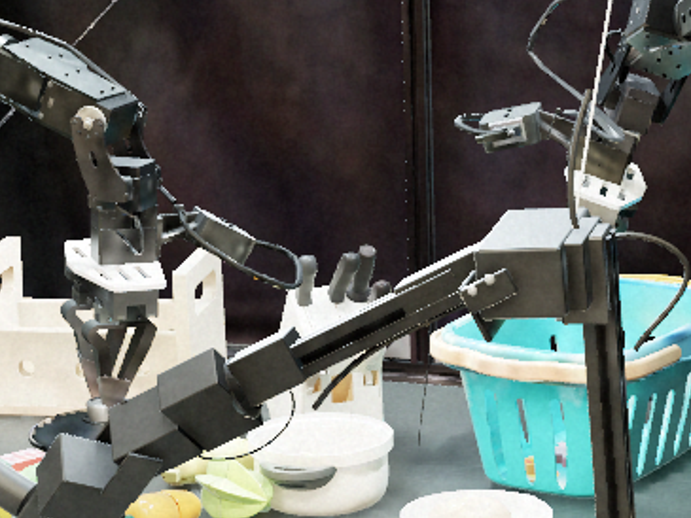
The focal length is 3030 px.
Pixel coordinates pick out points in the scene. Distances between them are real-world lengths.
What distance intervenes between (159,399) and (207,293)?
101.7 cm

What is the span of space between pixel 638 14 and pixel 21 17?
0.738 m

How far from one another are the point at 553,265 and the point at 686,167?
41.02 inches

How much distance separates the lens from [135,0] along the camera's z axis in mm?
2806

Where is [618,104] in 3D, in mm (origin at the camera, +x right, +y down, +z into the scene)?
(219, -124, 2434)

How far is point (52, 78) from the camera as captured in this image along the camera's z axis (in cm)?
230.4

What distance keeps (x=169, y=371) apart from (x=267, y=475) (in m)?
0.653

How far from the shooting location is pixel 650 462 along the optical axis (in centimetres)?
246.6

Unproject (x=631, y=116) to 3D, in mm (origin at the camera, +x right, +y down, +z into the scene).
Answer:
(229, -114, 2429)

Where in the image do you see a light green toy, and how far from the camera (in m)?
(258,492), 2.376 m

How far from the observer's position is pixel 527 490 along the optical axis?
8.052 feet

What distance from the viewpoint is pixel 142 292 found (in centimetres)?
227.7

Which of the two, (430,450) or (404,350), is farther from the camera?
(404,350)

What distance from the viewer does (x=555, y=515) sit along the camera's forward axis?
94.17 inches

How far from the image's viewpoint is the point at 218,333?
275.0 centimetres

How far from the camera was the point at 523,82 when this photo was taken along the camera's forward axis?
2.686m
